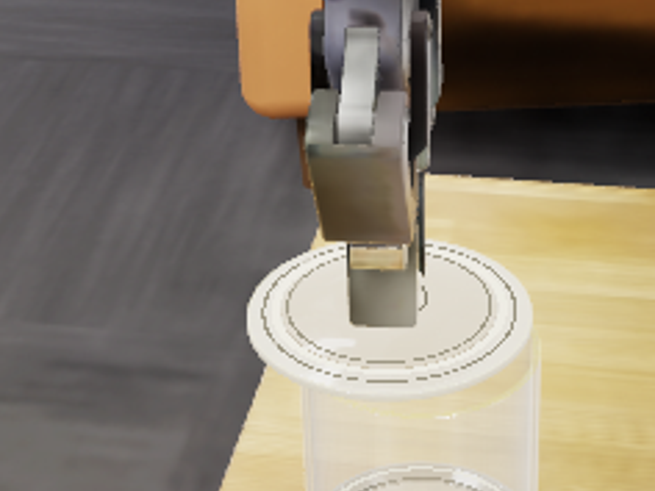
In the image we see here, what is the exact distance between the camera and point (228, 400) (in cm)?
212.2

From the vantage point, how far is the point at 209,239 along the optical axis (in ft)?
7.838

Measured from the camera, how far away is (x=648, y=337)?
2.941 ft

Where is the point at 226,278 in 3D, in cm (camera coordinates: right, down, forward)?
(-11.3, 3.7, 231.8)

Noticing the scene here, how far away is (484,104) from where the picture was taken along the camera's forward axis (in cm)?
234.7

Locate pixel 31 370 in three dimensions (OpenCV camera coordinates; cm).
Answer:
(-31.1, 13.2, 217.8)

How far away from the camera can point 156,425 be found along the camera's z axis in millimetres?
2089

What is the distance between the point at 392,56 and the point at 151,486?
1.461 metres

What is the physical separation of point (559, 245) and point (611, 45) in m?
1.365

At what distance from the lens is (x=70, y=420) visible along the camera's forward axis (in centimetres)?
210.1

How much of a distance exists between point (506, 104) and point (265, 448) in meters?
1.548

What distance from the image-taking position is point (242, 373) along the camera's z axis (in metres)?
2.163

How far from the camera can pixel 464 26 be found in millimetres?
2275
